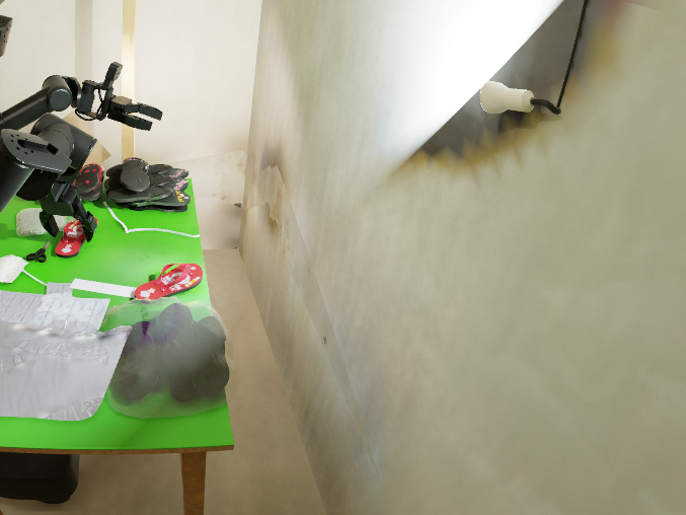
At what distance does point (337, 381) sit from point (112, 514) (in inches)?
34.03

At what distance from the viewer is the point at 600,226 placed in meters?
0.568

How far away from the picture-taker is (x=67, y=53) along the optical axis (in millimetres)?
1822

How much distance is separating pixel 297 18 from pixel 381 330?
117.6 centimetres

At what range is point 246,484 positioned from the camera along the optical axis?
151.1cm

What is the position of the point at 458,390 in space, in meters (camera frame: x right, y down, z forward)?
(0.224, 0.246, 0.861)

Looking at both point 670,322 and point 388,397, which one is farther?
point 388,397

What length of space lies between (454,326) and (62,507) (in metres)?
1.352

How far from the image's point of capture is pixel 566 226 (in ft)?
2.044

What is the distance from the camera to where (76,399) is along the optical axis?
2.180ft

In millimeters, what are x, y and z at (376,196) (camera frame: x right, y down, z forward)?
(83, -148, 1154)

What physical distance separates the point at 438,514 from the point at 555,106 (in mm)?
793

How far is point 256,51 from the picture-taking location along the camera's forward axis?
2.185m

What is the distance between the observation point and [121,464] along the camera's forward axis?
143.2cm

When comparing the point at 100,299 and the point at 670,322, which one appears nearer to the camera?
the point at 670,322

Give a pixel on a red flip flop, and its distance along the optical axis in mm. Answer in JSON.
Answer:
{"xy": [192, 273], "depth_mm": 1021}

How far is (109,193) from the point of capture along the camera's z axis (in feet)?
3.981

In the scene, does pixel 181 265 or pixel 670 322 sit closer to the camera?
pixel 670 322
